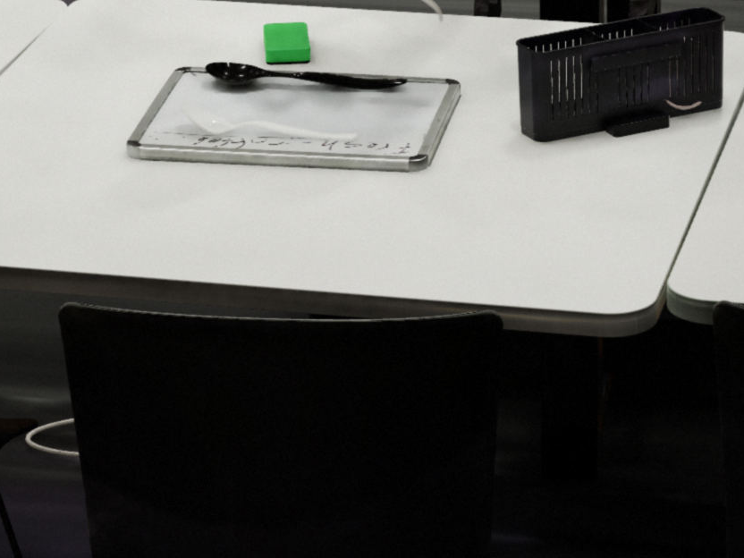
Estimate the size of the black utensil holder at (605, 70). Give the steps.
Actual span ~ 25.9 cm
Edges: (519, 96), (723, 60)
Apparent span = sqrt((723 - 519)**2 + (96 - 60)**2) = 207 px
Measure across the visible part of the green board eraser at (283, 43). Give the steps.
Actual span ~ 5.6 cm
Edges: (264, 44), (309, 42)
Apparent span = sqrt((309 - 264)**2 + (44 - 42)**2) = 45 px
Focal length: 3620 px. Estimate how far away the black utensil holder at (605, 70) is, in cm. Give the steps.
Depth = focal length * actual span / apparent span = 3620 * 25.9 / 207 = 452.9 cm
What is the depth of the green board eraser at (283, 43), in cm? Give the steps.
Depth = focal length * actual span / apparent span = 3620 * 5.6 / 45 = 450.5 cm
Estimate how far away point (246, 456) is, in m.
3.657
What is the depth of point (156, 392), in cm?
366.6
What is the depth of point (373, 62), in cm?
453.3
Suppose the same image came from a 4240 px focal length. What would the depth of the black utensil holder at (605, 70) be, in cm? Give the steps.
Depth = focal length * actual span / apparent span = 4240 * 25.9 / 207 = 530.5 cm
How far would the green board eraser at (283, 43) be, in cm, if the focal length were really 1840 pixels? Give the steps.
Depth = focal length * actual span / apparent span = 1840 * 5.6 / 45 = 229.0 cm
